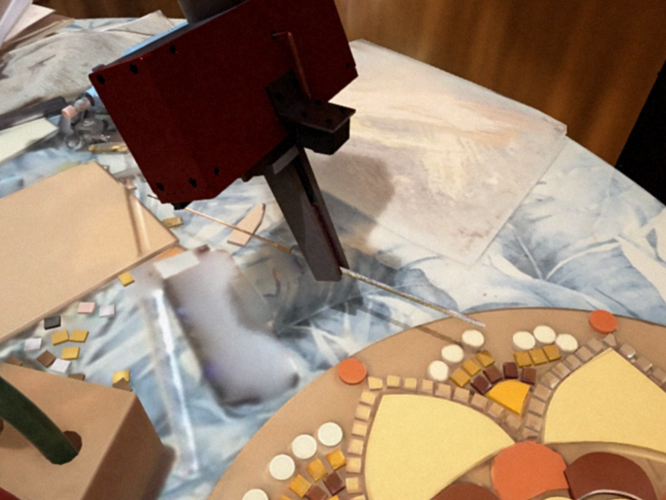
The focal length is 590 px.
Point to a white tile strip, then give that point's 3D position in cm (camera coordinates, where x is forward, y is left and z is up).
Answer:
(1, 152), at (55.1, 30.8, 9.1)

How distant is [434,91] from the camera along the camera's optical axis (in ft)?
2.037

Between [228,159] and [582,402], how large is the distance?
26.7cm

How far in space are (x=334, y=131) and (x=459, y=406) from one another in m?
0.190

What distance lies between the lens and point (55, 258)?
46.5 cm

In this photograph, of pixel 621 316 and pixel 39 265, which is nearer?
pixel 621 316

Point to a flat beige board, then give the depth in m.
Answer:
(93, 218), 0.494 m

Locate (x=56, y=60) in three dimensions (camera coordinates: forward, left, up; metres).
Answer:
(0.611, 0.285, 0.195)

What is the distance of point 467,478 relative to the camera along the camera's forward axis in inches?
13.81

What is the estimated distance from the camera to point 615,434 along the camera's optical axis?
36.5cm

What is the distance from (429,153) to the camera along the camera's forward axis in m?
0.556

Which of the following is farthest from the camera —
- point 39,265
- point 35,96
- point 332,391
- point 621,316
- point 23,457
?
point 35,96

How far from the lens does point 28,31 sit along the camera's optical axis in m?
0.645

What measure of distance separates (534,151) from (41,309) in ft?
1.449

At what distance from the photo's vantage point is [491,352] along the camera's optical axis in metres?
0.407

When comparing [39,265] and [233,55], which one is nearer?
[233,55]

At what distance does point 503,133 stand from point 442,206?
0.401 ft

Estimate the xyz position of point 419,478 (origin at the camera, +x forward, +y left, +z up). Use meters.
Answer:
(0.348, -0.051, -0.133)

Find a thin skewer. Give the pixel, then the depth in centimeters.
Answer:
(356,276), 39.8 centimeters

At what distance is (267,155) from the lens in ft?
1.091
